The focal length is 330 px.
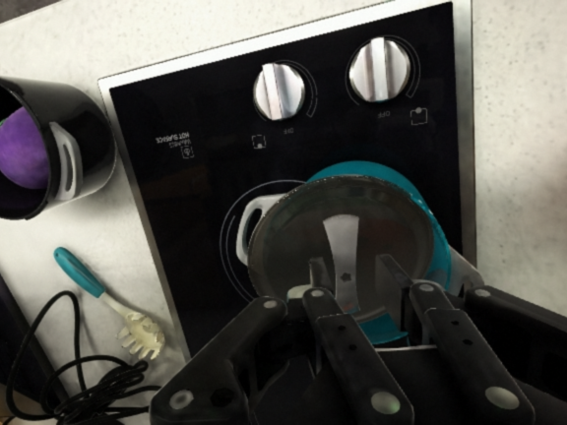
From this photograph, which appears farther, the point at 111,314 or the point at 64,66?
the point at 111,314

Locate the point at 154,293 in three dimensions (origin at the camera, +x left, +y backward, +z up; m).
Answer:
(0.143, -0.365, -0.090)

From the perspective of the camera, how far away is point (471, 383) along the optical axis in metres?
0.075

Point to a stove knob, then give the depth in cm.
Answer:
(388,76), 22.9 cm

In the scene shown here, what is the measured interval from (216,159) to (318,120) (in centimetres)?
9.6

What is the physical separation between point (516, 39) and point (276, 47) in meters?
0.162

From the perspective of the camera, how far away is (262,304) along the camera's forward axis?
12.1 cm

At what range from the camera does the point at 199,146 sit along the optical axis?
11.46 inches

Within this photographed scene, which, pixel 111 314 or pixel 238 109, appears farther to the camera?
pixel 111 314

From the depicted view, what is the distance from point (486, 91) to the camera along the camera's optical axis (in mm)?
228

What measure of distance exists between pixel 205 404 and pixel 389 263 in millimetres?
107

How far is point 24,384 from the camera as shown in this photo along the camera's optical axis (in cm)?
46.0

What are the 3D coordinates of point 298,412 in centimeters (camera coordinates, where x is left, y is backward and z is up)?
(-0.4, -7.8, -4.7)

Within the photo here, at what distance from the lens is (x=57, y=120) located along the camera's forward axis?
0.253m

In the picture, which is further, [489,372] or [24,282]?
[24,282]

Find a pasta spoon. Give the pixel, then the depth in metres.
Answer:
(146, 333), 0.383 metres

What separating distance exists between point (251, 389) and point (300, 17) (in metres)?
0.245

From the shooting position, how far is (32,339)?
43.7 cm

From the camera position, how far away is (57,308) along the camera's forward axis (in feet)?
1.358
